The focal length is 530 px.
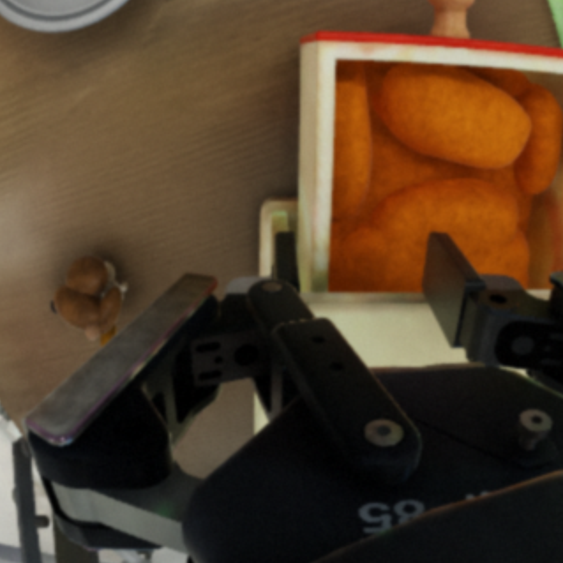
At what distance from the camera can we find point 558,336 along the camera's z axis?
0.404 ft

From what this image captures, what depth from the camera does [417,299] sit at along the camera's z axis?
178mm

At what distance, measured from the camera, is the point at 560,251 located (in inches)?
8.11

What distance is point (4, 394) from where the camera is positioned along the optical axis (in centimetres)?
33.6

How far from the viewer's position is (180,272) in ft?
0.961

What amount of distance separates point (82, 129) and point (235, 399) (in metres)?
0.188

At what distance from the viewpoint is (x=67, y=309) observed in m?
0.263

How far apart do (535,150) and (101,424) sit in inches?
7.45

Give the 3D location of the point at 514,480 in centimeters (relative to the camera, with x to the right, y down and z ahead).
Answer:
(3.6, 3.2, 7.4)

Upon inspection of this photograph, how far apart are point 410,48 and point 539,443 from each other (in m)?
0.128

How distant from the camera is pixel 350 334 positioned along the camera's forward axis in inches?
7.15

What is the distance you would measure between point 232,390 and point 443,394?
250 millimetres

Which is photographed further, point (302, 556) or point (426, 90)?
point (426, 90)

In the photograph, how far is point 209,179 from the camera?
0.882 ft

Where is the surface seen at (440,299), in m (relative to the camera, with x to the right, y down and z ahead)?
(0.048, 0.006, 0.158)

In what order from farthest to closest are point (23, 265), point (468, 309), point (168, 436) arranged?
point (23, 265) → point (468, 309) → point (168, 436)

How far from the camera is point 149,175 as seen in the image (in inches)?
10.51

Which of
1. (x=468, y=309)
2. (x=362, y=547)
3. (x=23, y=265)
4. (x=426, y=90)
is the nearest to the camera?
(x=362, y=547)

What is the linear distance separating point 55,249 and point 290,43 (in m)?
0.172

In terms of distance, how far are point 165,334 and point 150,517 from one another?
0.121 feet

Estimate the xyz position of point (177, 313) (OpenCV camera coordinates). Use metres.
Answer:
(-0.021, 0.007, 0.109)

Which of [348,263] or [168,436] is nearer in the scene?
[168,436]

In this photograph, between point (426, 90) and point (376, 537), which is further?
point (426, 90)
